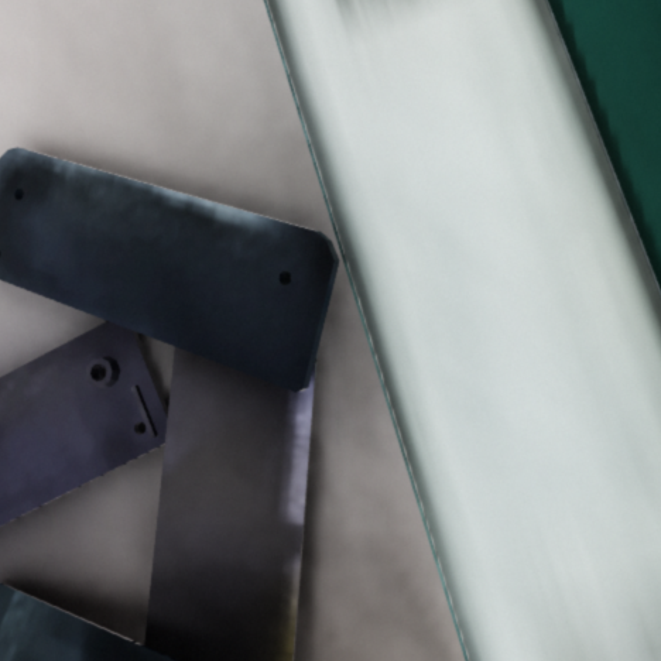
**For this image, determine the depth of point (479, 475). In mm, please.**
Approximately 150 mm.

**For this image, determine the depth of point (582, 160). In mm, please.**
Approximately 147 mm.

**For this image, determine the depth of point (310, 365). In mm, please.**
Approximately 156 mm.

**For this image, determine the depth of point (432, 235). In mm, please.**
Approximately 153 mm.

**For this image, determine the depth of point (490, 393). In mm, please.**
Approximately 150 mm.

**For this image, determine the depth of point (312, 208). In mm, please.**
Approximately 181 mm.

